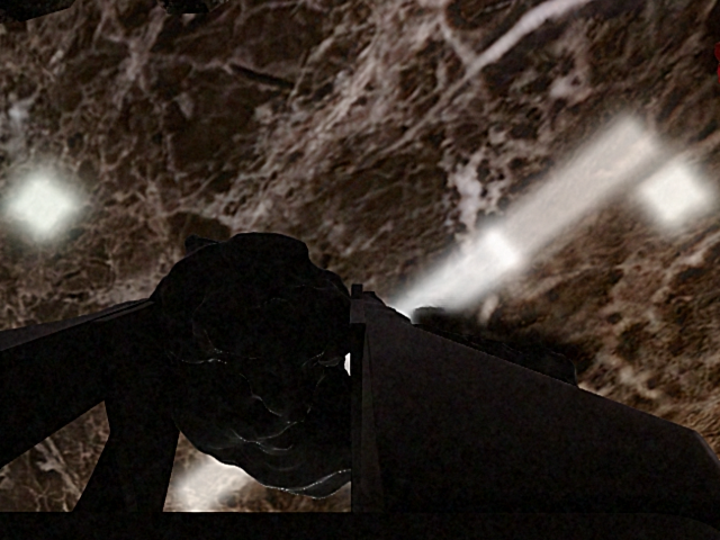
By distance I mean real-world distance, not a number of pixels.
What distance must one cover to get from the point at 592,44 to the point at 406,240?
0.07 meters

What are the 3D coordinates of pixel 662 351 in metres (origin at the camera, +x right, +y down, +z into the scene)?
(0.095, 0.026, 0.206)

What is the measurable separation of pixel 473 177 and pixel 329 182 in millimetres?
40

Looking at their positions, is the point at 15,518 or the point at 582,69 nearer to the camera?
the point at 15,518

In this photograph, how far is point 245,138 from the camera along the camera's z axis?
0.18 meters

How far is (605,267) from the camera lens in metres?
0.19

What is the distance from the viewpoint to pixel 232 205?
0.604 ft

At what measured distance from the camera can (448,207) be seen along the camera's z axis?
0.18m

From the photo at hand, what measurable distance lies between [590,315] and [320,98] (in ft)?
0.34

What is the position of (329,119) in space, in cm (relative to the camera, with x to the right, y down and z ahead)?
(-0.8, -4.0, 17.4)

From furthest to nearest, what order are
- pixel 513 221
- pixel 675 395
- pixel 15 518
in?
1. pixel 675 395
2. pixel 513 221
3. pixel 15 518

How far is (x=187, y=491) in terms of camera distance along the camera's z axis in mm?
231

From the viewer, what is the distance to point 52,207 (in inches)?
7.25

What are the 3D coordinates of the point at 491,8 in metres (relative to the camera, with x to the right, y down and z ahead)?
(0.032, -0.064, 0.162)

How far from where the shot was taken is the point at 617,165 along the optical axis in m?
0.18

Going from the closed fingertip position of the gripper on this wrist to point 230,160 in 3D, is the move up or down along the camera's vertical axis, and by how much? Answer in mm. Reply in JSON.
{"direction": "up", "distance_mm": 40}

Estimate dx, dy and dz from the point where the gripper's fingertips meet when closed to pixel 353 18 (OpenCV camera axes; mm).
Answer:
(14, -72, 51)

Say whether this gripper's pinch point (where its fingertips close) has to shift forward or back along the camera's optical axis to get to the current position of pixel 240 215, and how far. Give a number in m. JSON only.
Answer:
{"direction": "forward", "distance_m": 0.074}

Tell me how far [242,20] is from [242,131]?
28 mm

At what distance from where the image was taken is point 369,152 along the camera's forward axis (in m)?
0.18

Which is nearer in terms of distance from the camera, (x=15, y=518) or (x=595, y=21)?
(x=15, y=518)

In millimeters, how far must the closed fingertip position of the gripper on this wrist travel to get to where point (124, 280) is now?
99

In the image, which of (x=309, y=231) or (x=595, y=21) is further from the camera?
(x=309, y=231)

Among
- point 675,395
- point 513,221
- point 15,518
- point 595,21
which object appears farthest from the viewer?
point 675,395

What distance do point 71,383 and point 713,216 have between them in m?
0.18

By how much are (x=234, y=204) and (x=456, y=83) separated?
68 mm

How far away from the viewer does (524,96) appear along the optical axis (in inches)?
6.73
